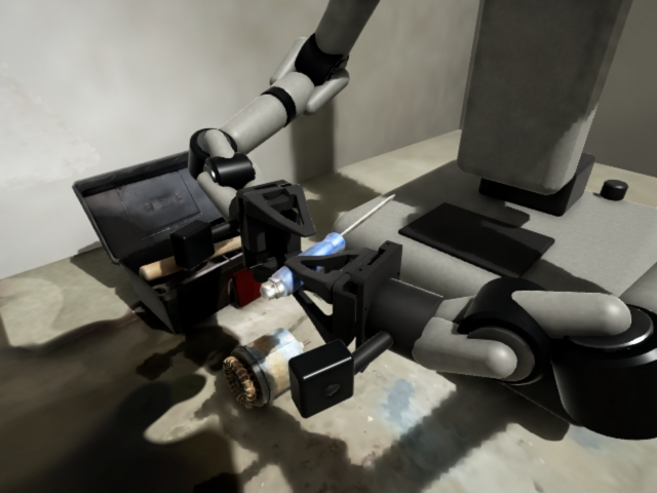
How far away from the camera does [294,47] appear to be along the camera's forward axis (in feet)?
2.220

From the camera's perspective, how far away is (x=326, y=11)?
0.625m

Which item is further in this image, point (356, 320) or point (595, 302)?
point (356, 320)

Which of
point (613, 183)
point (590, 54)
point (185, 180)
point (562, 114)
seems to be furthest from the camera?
point (185, 180)

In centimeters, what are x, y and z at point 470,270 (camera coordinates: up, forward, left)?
(-3.5, 56.4, -20.5)

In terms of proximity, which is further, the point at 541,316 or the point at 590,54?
the point at 590,54

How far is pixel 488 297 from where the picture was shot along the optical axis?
0.264m

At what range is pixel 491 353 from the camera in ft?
0.787

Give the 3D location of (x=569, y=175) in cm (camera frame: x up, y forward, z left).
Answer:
(10.7, 58.8, -36.2)

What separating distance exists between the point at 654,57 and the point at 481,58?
1104mm

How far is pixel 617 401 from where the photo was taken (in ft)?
0.703

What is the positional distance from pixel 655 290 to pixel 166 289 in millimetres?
737

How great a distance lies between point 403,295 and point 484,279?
29.0 centimetres

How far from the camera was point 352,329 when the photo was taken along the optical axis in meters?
0.318

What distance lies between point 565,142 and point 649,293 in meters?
0.363

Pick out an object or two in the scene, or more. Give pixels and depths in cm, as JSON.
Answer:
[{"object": "rusty metal cylinder", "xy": [268, 353], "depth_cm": 56.8}, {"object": "blue screwdriver", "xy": [290, 285], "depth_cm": 35.7}]

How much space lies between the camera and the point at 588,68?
0.491m

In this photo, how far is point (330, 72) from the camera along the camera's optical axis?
2.169 feet
